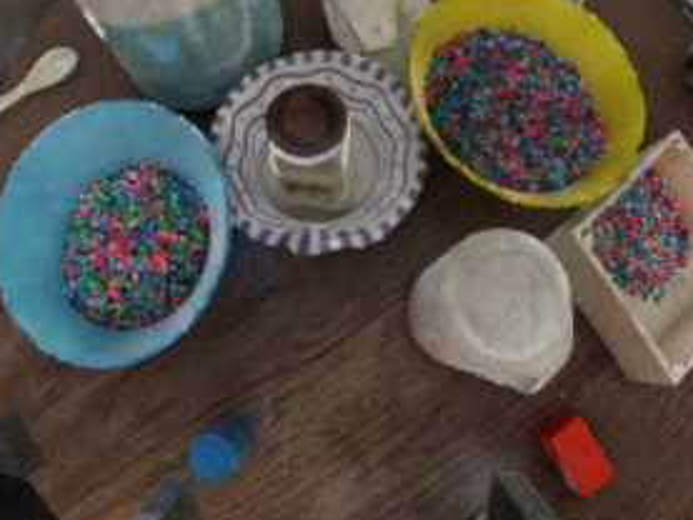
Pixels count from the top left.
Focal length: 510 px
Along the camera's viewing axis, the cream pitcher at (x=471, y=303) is 0.250 meters out.
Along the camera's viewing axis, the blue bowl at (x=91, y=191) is 0.343 meters out.
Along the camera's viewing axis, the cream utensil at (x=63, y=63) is 0.368 meters out.
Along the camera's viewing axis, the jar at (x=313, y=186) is 0.300 meters out.
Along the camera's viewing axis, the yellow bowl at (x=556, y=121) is 0.343 meters out.
